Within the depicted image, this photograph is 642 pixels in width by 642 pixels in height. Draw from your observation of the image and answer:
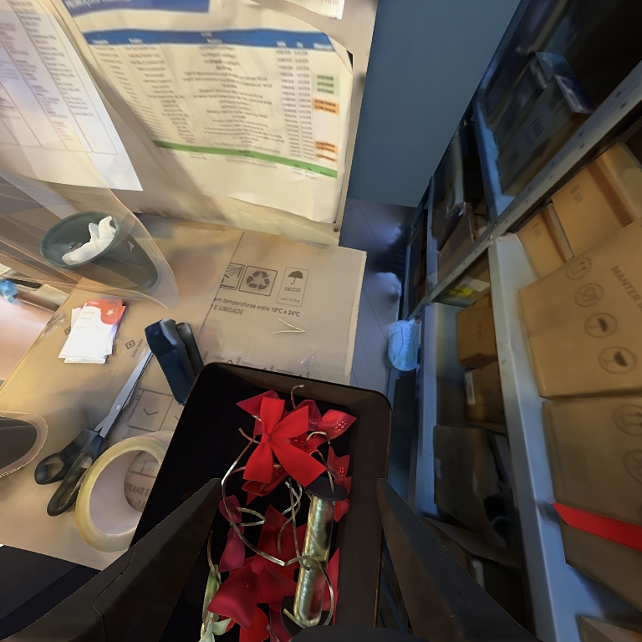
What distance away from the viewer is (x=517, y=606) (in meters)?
0.361

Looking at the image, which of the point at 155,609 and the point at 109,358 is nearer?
the point at 155,609

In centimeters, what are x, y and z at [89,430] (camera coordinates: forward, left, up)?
(27.0, 31.7, -15.0)

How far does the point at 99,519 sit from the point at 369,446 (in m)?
0.308

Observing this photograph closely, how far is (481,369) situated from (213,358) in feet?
2.570

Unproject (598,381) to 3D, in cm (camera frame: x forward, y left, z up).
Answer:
(29.0, -40.8, -8.9)

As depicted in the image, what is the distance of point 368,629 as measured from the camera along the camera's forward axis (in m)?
0.012

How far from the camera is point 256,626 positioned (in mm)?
194

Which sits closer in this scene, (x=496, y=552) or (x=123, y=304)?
(x=123, y=304)

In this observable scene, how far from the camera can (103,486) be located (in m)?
0.233

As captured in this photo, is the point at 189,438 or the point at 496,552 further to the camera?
the point at 496,552

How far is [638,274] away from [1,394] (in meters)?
0.925

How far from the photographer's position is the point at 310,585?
191mm

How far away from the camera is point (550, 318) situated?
372 mm

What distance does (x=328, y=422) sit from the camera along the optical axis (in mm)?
247

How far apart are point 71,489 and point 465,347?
97.8cm

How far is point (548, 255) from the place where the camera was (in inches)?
17.71
